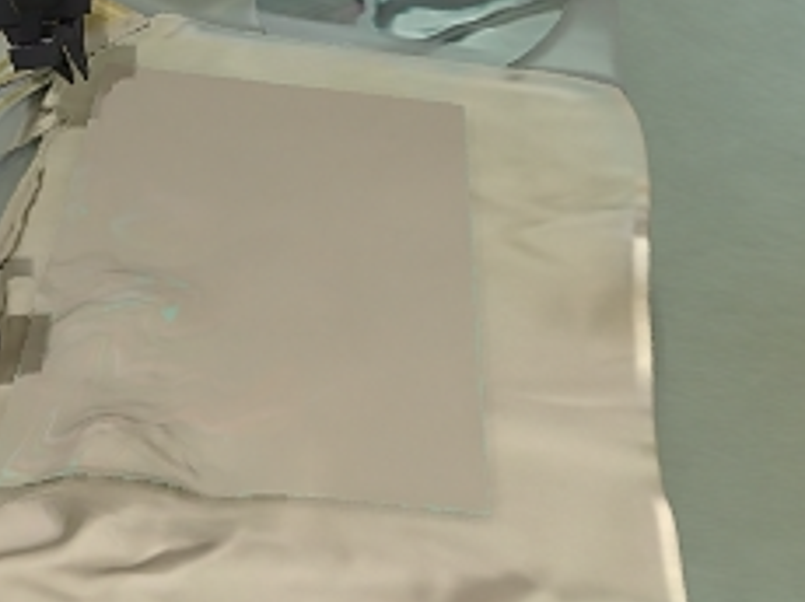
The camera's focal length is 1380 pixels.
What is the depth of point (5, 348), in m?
1.271
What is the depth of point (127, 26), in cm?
167.6
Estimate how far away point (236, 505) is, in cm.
117.7
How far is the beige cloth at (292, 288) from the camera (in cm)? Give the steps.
True size ~ 42.1 cm
Edges: (42, 274), (475, 299)
Size in the image = sqrt((475 - 42)**2 + (299 - 274)**2) = 434 px
Distance from the camera = focal length * true size / size in the image = 1380 * 42.1 / 434 = 133.9 cm
